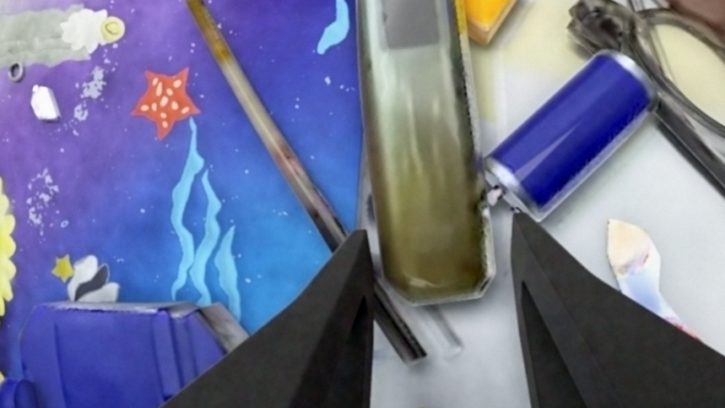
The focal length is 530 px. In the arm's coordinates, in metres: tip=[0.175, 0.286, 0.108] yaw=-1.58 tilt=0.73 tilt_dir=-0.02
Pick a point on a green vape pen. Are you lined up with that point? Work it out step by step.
Green vape pen: pixel (410, 91)
Spot straight below the gripper: (439, 241)
Gap right in the picture: about -0.004 m
Gap up in the picture: about 0.034 m
Picture right, in the arm's axes = (cos(yaw), sin(yaw)) = (cos(-1.58), sin(-1.58)) = (-0.009, -1.000)
Picture up, in the arm's axes = (-sin(yaw), cos(yaw)) = (1.000, -0.009)
Move = gap right * picture right + gap up * picture up = -0.004 * (-0.009, -1.000) + 0.034 * (1.000, -0.009) = (0.034, 0.004) m
Target = tip + move = (0.175, 0.286) + (0.034, 0.004) = (0.209, 0.290) m
Length of the move = sqrt(0.034^2 + 0.004^2) = 0.034 m
Lined up (within 0.02 m)? 0.034 >= 0.02, so no
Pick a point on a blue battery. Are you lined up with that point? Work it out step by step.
Blue battery: pixel (568, 142)
Spot straight below the gripper: (439, 241)
Gap right in the picture: about 0.031 m
Gap up in the picture: about 0.021 m
Picture right, in the arm's axes = (cos(yaw), sin(yaw)) = (cos(-1.58), sin(-1.58)) = (-0.009, -1.000)
Picture up, in the arm's axes = (-sin(yaw), cos(yaw)) = (1.000, -0.009)
Move = gap right * picture right + gap up * picture up = 0.031 * (-0.009, -1.000) + 0.021 * (1.000, -0.009) = (0.021, -0.031) m
Target = tip + move = (0.175, 0.286) + (0.021, -0.031) = (0.196, 0.255) m
Length of the move = sqrt(0.021^2 + (-0.031)^2) = 0.037 m
Lined up (within 0.02 m)? 0.037 >= 0.02, so no
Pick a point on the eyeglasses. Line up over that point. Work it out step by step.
Eyeglasses: pixel (596, 21)
Spot straight below the gripper: (439, 241)
Gap right in the picture: about 0.045 m
Gap up in the picture: about 0.053 m
Picture right, in the arm's axes = (cos(yaw), sin(yaw)) = (cos(-1.58), sin(-1.58)) = (-0.009, -1.000)
Picture up, in the arm's axes = (-sin(yaw), cos(yaw)) = (1.000, -0.009)
Move = gap right * picture right + gap up * picture up = 0.045 * (-0.009, -1.000) + 0.053 * (1.000, -0.009) = (0.053, -0.045) m
Target = tip + move = (0.175, 0.286) + (0.053, -0.045) = (0.228, 0.241) m
Length of the move = sqrt(0.053^2 + (-0.045)^2) = 0.070 m
Lined up before moving (within 0.02 m)? 0.070 >= 0.02, so no
